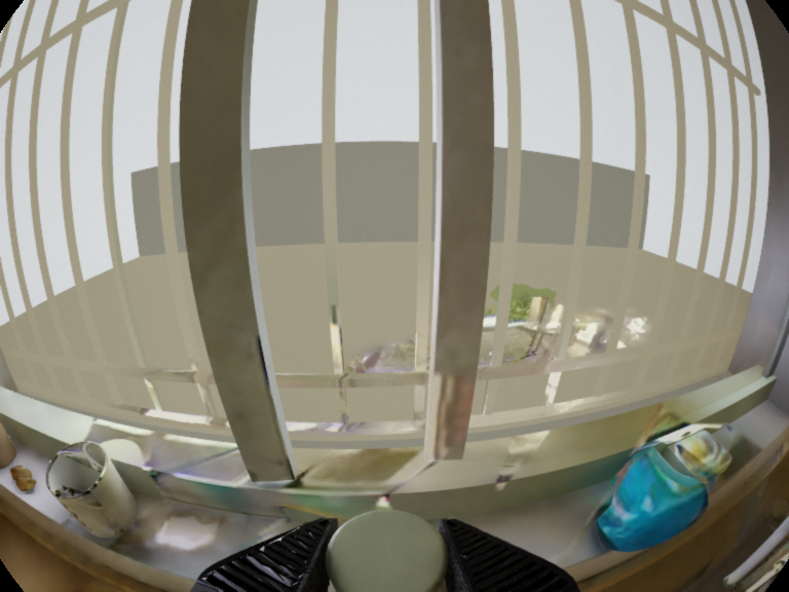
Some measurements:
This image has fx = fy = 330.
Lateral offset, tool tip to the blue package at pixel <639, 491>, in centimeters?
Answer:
25.9 centimeters right.
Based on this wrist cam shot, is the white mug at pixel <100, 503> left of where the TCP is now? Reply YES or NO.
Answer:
YES.
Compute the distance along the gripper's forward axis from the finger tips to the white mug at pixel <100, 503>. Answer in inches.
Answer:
Approx. 3.6 inches.
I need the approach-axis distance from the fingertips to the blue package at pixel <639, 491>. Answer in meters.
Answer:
Approx. 0.130 meters.
